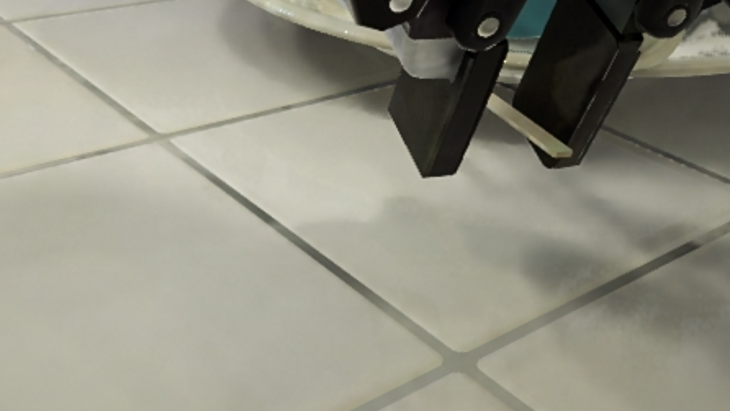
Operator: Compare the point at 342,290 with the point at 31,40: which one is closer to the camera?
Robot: the point at 342,290
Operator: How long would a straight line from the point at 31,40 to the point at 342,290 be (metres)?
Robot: 0.174 metres
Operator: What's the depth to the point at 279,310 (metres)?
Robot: 0.180 metres
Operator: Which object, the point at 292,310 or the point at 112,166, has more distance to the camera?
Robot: the point at 112,166
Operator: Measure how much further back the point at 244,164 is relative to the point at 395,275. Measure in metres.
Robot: 0.040 metres
